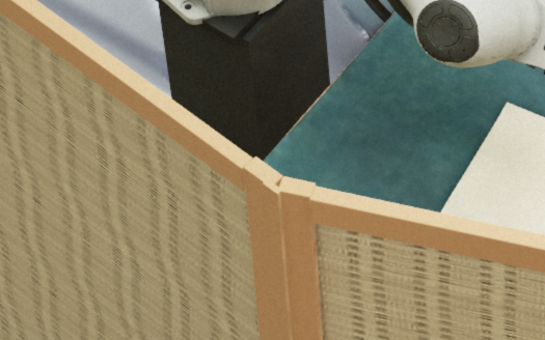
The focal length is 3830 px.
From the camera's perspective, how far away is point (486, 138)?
440.3 centimetres

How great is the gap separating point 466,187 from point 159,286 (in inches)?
35.12

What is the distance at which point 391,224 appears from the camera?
317.5cm

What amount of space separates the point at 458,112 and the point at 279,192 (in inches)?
49.92

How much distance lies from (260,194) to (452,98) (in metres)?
1.25

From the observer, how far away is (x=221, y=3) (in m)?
4.50

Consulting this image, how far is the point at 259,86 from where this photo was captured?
4.60m

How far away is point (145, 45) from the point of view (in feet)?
16.26

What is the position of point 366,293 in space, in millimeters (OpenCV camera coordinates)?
(81, 107, 3291)

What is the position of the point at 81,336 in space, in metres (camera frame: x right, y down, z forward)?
(-0.188, 0.164, 3.776)

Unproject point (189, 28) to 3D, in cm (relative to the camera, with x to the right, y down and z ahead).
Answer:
(-10.0, -17.0, 458.5)

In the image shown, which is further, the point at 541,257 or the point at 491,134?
the point at 491,134

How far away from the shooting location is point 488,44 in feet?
13.21

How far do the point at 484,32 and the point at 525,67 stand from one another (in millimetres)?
454

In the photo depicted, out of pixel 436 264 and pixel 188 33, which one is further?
pixel 188 33

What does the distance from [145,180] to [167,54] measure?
1.29m

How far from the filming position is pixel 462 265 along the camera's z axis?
3211mm

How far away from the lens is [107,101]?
3.34 meters

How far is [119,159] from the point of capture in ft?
11.17

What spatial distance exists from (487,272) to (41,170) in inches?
21.10
